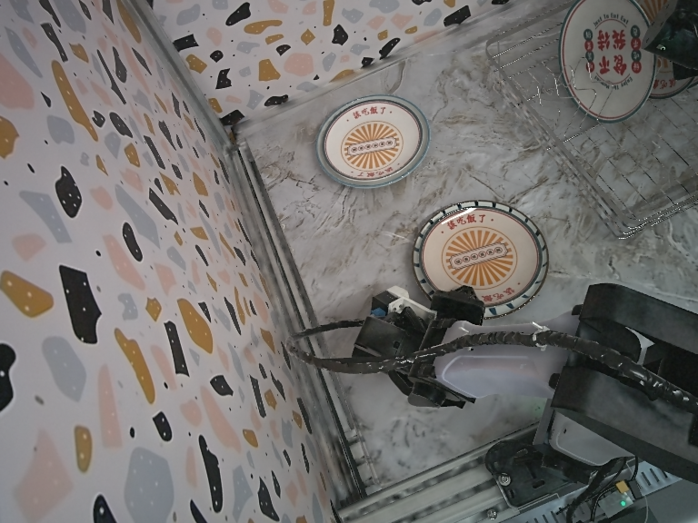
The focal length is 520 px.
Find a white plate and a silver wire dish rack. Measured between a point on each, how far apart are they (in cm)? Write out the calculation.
White plate: at (503, 275), depth ~ 77.9 cm
Silver wire dish rack: at (568, 153), depth ~ 75.1 cm
Offset across the image ~ 19.5 cm
Depth offset = 77.9 - 75.1 = 2.8 cm
Total distance = sqrt(offset across the image**2 + depth offset**2) = sqrt(19.5**2 + 2.8**2) = 19.7 cm
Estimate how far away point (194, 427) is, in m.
0.425
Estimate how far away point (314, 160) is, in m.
0.972
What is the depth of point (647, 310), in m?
0.334
